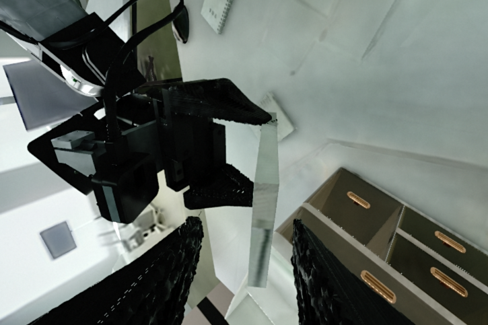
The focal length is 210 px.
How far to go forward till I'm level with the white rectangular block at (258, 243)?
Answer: 0.9 cm.
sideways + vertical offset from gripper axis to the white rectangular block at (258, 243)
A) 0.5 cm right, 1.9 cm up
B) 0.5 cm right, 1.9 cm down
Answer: B
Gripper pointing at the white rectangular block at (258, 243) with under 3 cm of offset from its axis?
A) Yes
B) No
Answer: A
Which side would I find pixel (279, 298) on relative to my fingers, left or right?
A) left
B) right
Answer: B
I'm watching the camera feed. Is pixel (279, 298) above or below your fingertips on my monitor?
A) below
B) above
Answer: A
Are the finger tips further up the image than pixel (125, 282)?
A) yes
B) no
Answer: A
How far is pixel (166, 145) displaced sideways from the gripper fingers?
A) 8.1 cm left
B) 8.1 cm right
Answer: A
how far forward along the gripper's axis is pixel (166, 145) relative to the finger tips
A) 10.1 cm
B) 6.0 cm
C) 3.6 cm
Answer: A
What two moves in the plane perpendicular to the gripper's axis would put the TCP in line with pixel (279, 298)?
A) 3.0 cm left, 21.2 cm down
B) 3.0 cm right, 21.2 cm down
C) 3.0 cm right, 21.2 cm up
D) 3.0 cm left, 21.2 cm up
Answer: B
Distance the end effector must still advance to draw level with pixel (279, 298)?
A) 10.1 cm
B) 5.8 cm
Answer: A
